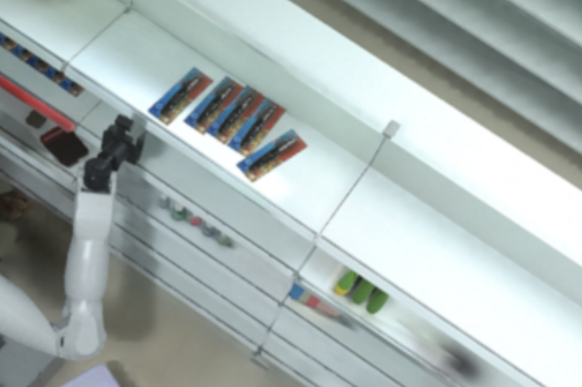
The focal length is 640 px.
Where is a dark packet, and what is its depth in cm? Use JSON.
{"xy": [53, 139], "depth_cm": 239.6}
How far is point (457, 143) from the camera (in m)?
2.04
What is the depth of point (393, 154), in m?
1.84
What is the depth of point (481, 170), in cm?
201.3
